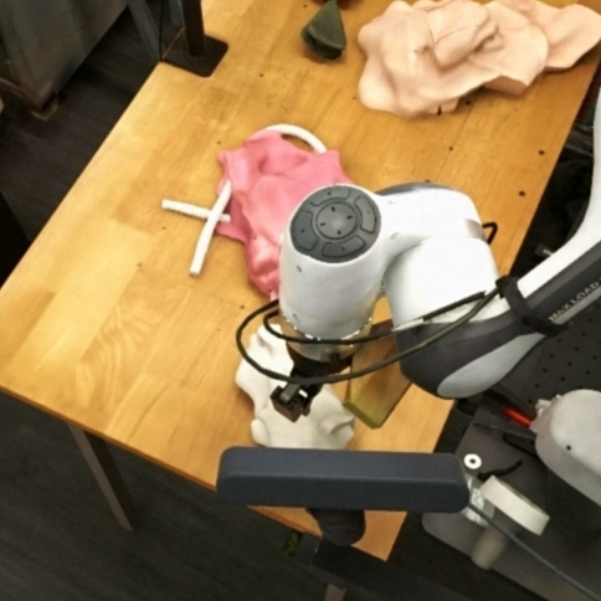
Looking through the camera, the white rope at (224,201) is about 1.3 metres away.
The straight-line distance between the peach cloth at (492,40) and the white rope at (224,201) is 0.5 metres.
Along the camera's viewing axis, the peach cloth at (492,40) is 1.4 metres out.
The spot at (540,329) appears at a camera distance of 0.7 metres.
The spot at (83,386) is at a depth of 1.2 metres.
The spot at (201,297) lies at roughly 1.3 metres from the camera.
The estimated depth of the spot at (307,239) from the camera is 0.8 metres.
